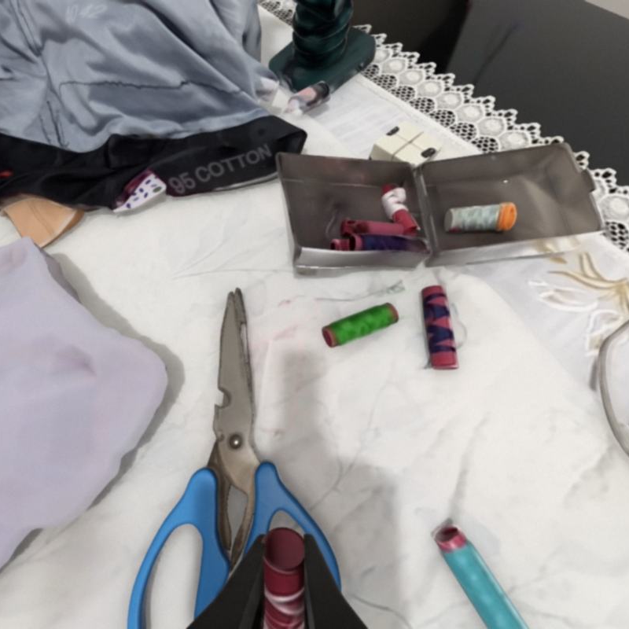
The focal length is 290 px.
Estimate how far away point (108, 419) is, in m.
0.161
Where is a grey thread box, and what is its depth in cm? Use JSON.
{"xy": [329, 188], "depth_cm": 22.1}
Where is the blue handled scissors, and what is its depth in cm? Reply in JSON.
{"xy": [226, 465], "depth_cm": 16.7}
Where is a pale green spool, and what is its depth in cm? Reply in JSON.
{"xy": [461, 215], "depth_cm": 21.4}
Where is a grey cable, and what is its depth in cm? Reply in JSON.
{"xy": [603, 380], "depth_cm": 17.5}
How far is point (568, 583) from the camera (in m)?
0.151
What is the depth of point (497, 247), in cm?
20.0
